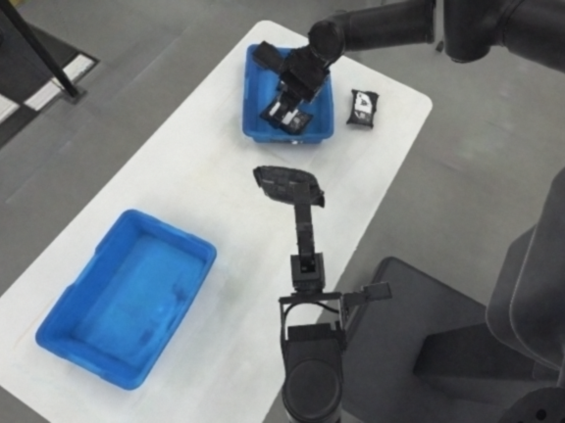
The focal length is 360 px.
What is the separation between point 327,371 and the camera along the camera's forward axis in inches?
17.47

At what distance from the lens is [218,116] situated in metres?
1.039

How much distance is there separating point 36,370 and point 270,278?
1.684 feet

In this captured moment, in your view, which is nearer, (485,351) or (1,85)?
(485,351)

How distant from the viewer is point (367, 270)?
162.1 cm

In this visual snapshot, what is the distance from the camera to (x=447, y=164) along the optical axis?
184.9 centimetres

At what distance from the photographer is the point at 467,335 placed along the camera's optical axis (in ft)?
2.949

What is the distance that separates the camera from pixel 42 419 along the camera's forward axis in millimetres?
1405

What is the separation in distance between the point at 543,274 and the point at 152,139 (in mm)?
948

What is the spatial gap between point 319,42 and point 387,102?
0.457 meters

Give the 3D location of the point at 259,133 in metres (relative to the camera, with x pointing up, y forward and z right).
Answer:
(0.200, 0.920, -0.056)

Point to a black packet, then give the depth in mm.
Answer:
(275,177), 596 mm

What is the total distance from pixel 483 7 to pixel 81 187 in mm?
1797

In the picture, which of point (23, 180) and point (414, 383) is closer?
point (414, 383)

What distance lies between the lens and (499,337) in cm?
46.4

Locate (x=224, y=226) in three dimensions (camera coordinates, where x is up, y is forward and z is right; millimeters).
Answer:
(-38, 906, -143)

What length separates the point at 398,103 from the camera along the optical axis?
41.82 inches

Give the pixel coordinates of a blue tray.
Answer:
[140,286]

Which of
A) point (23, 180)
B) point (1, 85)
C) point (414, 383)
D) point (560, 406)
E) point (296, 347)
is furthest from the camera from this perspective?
point (1, 85)
